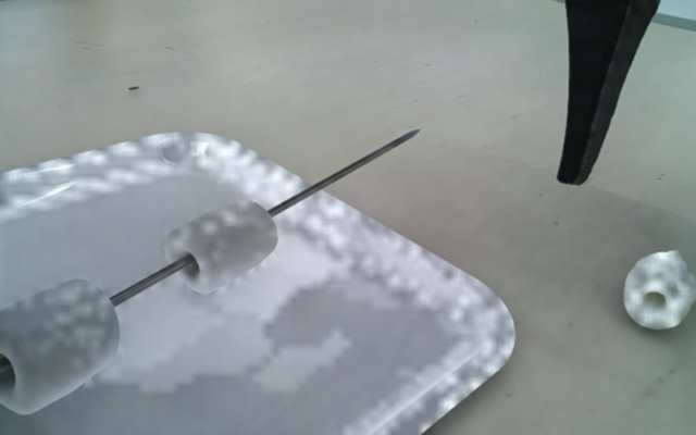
<question>Depth-wise, how much farther is the spot at pixel x=182, y=101 than the metal skewer at x=325, y=182?
Options: 0.166m | 0.313m</question>
<answer>0.166m</answer>
<question>Depth estimate for the spot at pixel x=199, y=108, please.
Options: 0.169m | 0.371m | 0.816m</question>
<answer>0.371m</answer>
<question>Estimate the distance from the camera to the spot at pixel x=17, y=141.
Options: 0.146m | 0.676m | 0.068m | 0.314m</question>
<answer>0.314m</answer>
<question>is the spot at pixel x=165, y=414 behind the spot at pixel x=560, y=119 depth-wise
Options: No | Yes</question>
<answer>No</answer>
<question>If I drew a straight line from the metal skewer at x=325, y=182 to the spot at pixel x=560, y=119, how long would it be?
Options: 0.245m | 0.052m | 0.146m | 0.087m</question>
<answer>0.245m</answer>
<question>How much distance separates the camera from the spot at pixel x=647, y=368?
Options: 0.097m | 0.213m | 1.017m | 0.465m</question>
<answer>0.213m</answer>
